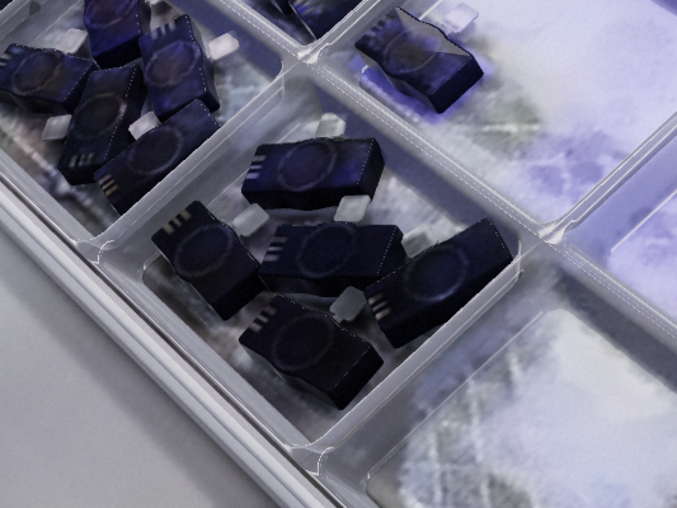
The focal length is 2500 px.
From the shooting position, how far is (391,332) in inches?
21.50

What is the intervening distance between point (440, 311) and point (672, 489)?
75mm

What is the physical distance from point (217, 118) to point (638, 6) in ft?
0.363

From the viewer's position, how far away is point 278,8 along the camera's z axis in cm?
63.8

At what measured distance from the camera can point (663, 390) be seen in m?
0.512

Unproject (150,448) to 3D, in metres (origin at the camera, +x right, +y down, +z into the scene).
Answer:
(-0.044, 0.046, 0.588)

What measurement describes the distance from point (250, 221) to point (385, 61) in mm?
51

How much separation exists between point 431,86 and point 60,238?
0.342 feet

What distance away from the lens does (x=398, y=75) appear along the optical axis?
1.951 feet

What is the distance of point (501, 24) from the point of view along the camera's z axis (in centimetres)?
60.1

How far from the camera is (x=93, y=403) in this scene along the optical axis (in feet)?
1.986

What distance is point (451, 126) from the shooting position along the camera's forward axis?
1.926ft

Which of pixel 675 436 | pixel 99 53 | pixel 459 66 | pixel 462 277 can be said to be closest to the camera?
pixel 675 436

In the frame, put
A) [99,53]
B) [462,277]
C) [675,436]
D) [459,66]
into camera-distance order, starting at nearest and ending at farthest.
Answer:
[675,436] → [462,277] → [459,66] → [99,53]

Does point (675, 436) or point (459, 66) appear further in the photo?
point (459, 66)

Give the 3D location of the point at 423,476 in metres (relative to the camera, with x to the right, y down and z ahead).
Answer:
(0.018, 0.047, 0.525)

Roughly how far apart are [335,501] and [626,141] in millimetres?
105

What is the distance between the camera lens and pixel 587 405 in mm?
518

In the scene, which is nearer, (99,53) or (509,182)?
(509,182)

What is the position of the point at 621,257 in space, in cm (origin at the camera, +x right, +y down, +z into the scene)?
(6.1, 0.1, 53.9)

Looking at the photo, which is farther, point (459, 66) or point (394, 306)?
point (459, 66)

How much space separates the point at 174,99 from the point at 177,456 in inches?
3.78

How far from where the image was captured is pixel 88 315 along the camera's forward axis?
625 mm
